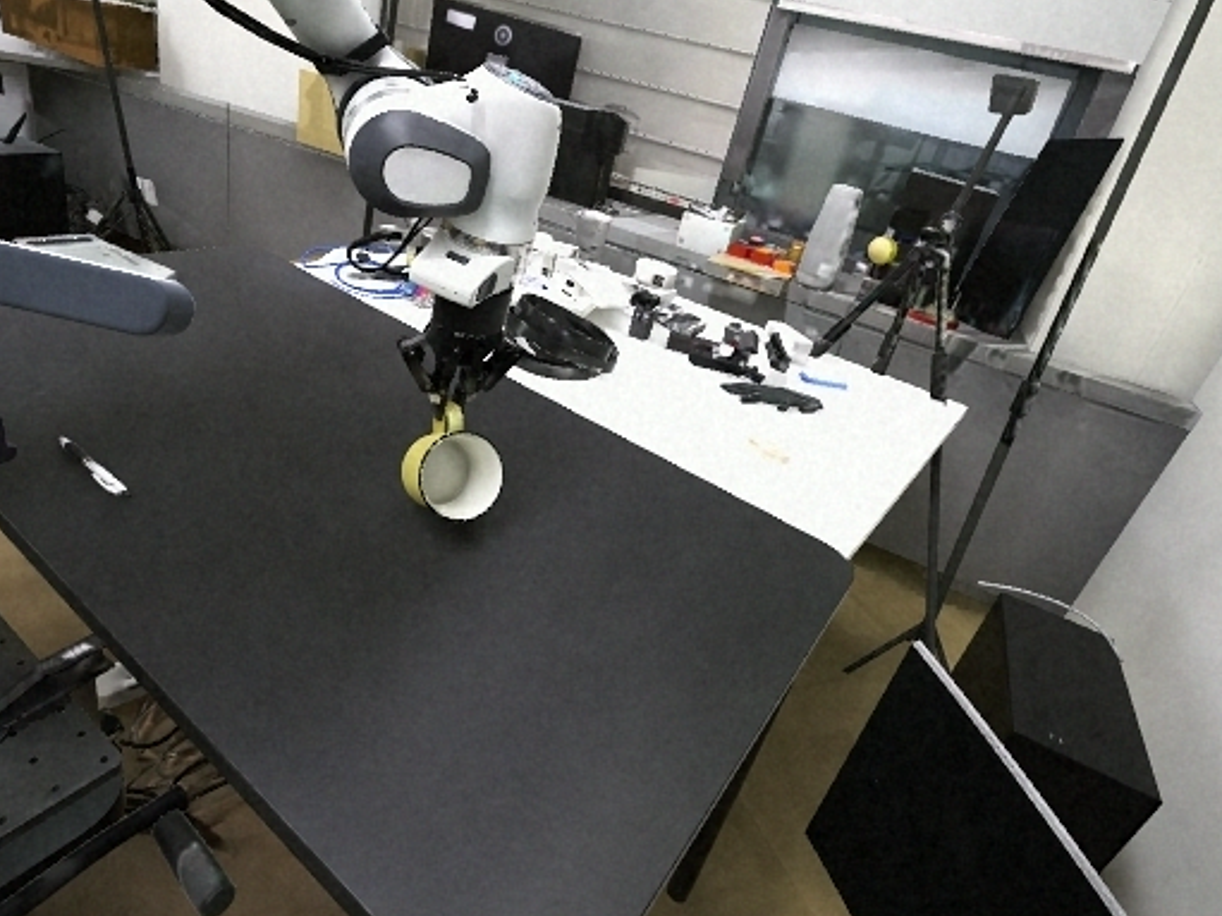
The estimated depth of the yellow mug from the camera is 0.85 m.
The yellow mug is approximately 0.11 m in width.
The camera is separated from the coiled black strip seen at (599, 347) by 1.32 m.
